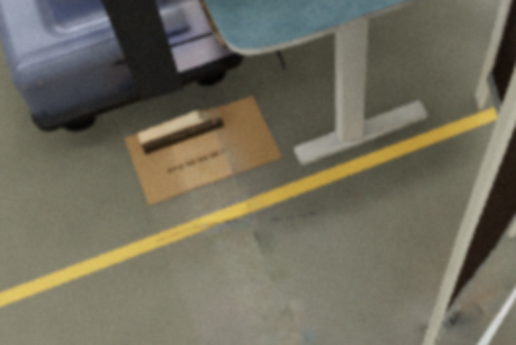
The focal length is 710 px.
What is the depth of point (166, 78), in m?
2.29
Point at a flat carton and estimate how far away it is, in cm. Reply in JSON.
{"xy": [250, 131], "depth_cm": 247.2}
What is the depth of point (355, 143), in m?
2.43
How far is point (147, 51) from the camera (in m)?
2.15
